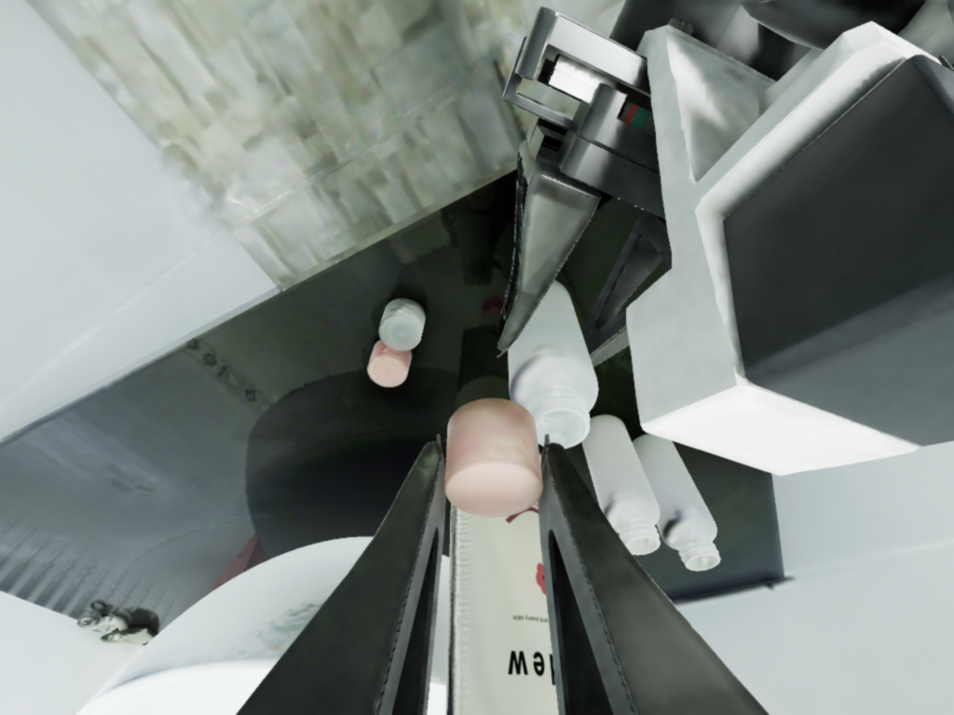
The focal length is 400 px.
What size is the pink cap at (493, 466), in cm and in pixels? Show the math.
Physical span ≈ 3.0 cm
Endpoints: (493, 398), (493, 517)
Span in pixels = 517 - 398 = 119 px
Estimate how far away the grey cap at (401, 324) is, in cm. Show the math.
Physical span ≈ 3.0 cm
Endpoints: (395, 349), (408, 299)
Span in pixels = √((408 - 395)² + (349 - 299)²) = 52 px
Distance from the camera = focal length · physical span / span in pixels = 400 · 3.0 / 52 = 23.1 cm
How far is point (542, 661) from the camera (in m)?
0.183
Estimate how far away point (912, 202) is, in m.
0.035
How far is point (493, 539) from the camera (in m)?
0.227
